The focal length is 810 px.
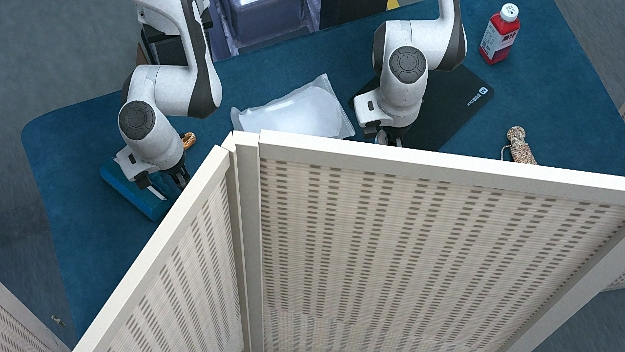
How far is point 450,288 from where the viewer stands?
3.893 ft

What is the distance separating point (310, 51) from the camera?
2.061m

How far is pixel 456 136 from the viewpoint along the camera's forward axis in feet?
6.462

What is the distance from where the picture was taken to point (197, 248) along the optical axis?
0.907 metres

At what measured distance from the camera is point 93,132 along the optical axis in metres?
1.945

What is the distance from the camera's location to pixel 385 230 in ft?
3.317

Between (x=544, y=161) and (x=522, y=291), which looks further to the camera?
(x=544, y=161)

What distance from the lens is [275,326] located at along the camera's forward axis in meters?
1.484

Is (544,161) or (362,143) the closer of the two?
(362,143)

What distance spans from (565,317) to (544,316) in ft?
0.097

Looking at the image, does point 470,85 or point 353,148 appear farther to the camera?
point 470,85

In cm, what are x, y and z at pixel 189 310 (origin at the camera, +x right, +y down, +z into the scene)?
(-15.3, 16.7, 101.0)

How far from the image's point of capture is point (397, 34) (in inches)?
60.77

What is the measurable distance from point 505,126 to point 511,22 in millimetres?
250

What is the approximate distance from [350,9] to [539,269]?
1.275m

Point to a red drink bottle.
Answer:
[505,30]

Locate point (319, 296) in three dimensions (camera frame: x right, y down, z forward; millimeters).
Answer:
(11, 191, 1289)

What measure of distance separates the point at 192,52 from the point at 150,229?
522mm
